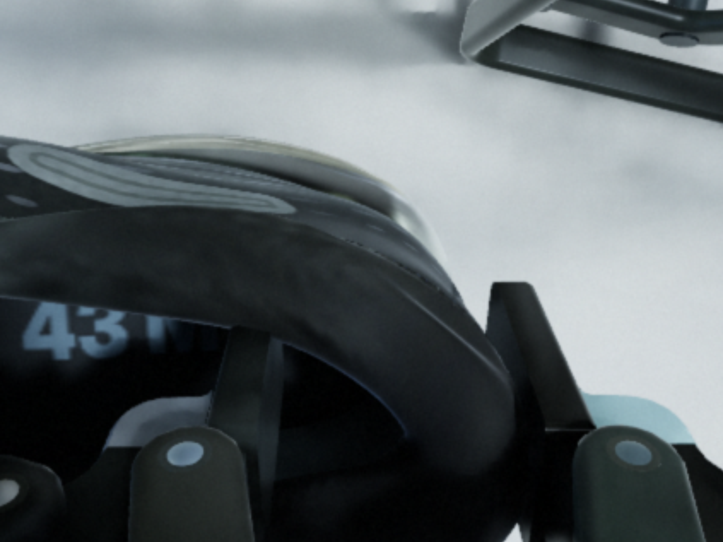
distance between the point at column 335, row 60 and the point at column 648, row 423 (centimeters):
15.8
closer to camera (the point at column 147, row 318 vs the point at column 158, row 310):
point at column 158, row 310
range to the point at column 717, row 224 (centimeters):
24.6
the point at column 335, row 60 observed depth (centimeters):
22.5
the point at column 648, row 423 camera distance (centimeters):
9.7
